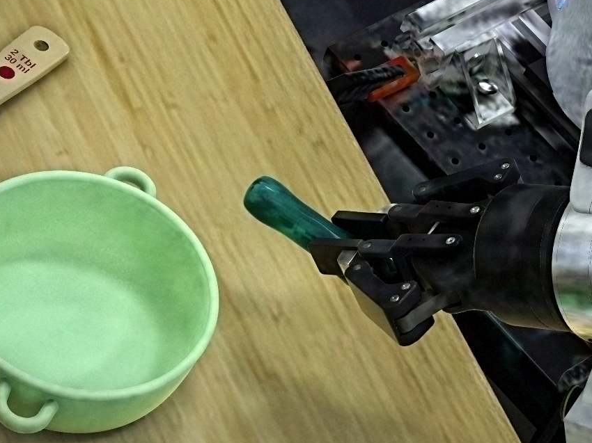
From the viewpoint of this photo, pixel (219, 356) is 161 cm away.
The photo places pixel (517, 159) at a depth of 186 cm.
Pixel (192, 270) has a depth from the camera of 159 cm.
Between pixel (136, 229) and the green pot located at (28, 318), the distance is 8 cm.
